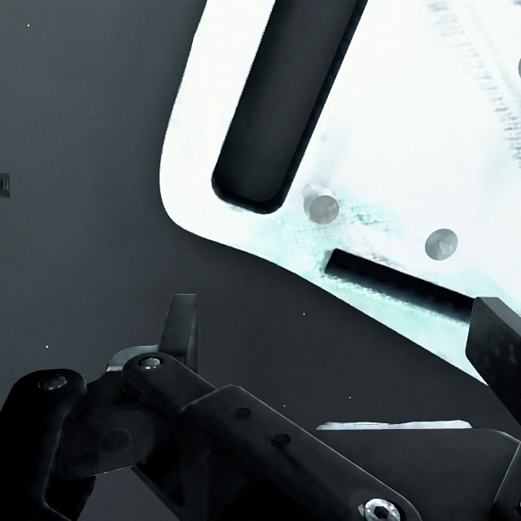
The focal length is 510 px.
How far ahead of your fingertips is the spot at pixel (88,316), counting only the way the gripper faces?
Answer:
Around 4.9 cm forward.
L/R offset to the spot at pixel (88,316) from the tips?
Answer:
Looks like 9.4 cm left.
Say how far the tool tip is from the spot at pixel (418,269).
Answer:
The spot at pixel (418,269) is 5.0 cm away.
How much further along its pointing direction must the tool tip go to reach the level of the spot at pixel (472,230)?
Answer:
Roughly 2.9 cm.
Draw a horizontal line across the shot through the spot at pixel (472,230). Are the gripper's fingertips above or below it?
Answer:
In the shot, the gripper's fingertips are below the spot at pixel (472,230).
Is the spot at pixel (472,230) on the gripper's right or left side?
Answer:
I'm going with right.
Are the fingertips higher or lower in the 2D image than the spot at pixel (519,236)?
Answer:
In the 2D image, the fingertips appear lower than the spot at pixel (519,236).
